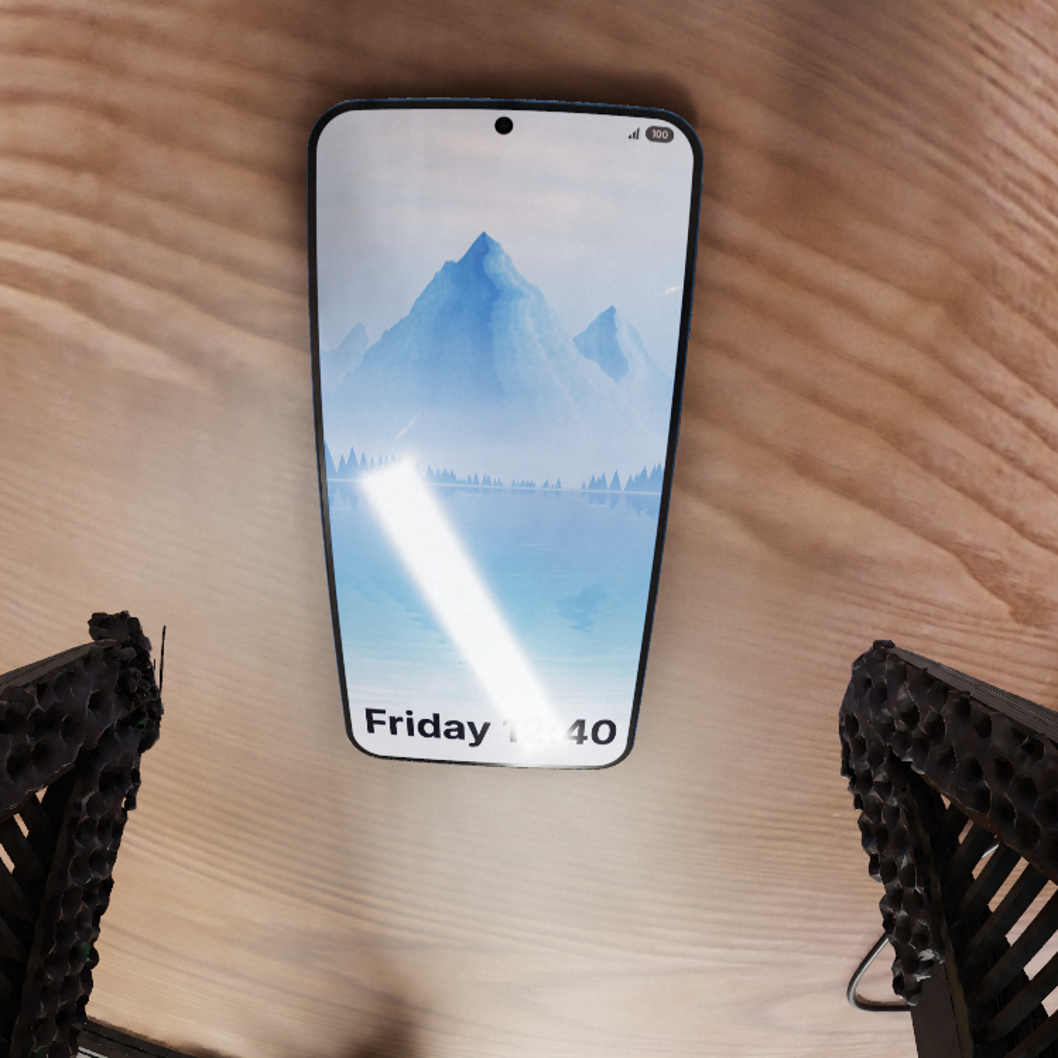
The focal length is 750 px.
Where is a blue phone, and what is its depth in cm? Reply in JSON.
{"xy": [504, 495], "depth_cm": 15.5}
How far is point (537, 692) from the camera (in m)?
0.17
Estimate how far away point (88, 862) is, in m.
0.07
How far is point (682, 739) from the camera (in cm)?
19.6
